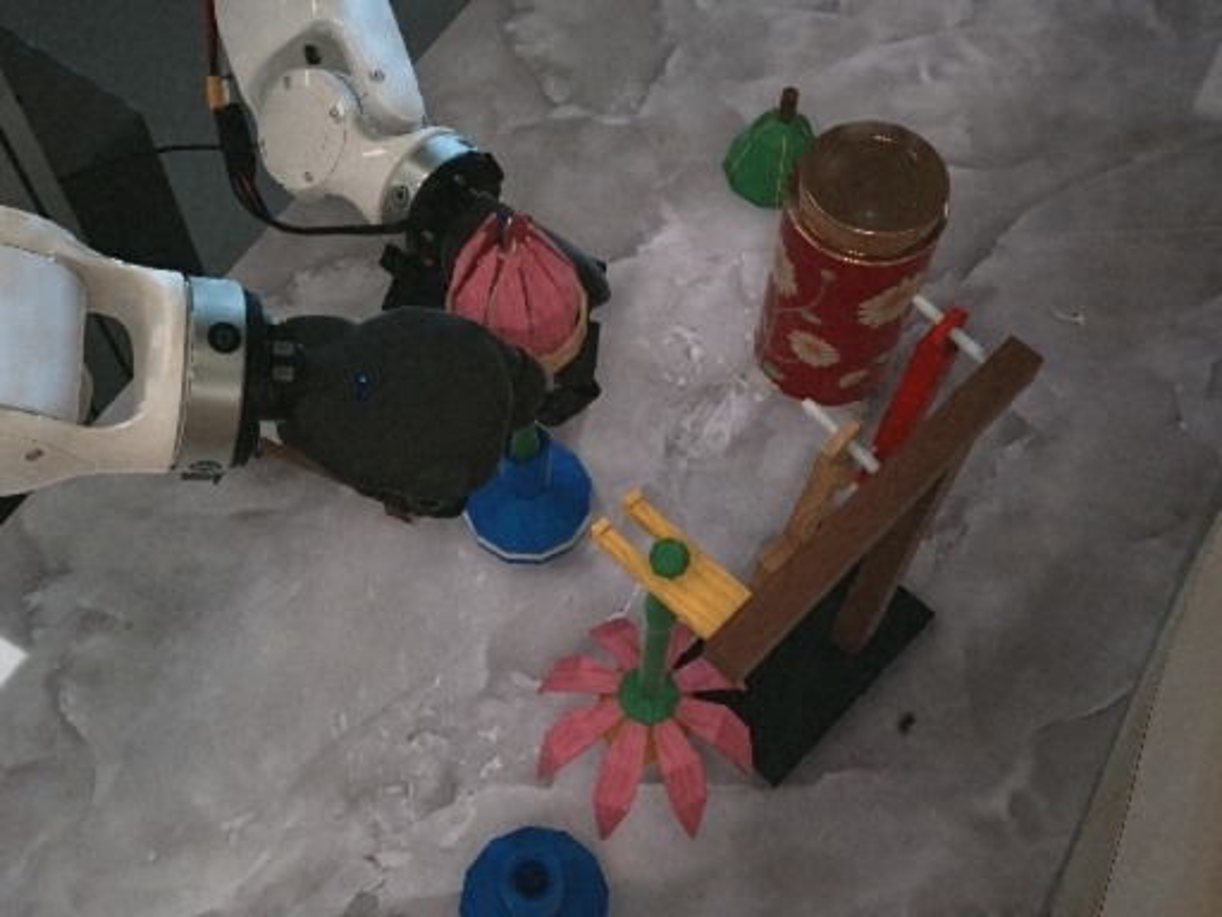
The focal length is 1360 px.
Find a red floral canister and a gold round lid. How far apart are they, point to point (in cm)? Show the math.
Red floral canister: pixel (805, 342), depth ≈ 91.8 cm
Gold round lid: pixel (843, 165), depth ≈ 83.6 cm
Offset in the image plane ≈ 10.2 cm
Depth offset = 91.8 - 83.6 = 8.2 cm
Straight-line distance = √(offset in the image plane² + depth offset²) = √(10.2² + 8.2²) = 13.1 cm
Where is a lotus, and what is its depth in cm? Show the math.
Location: (633, 722)
Edges: (566, 656), (708, 793)
Size in the image = √((708 - 566)² + (793 - 656)²) = 197 px
Real size ≈ 11.1 cm
Distance = focal length × real size / size in the image = 1360 × 11.1 / 197 = 76.6 cm
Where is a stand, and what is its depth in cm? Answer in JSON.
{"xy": [829, 653], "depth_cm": 88.0}
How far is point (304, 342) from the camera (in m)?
0.580
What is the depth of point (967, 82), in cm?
113.4
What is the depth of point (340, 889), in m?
0.810
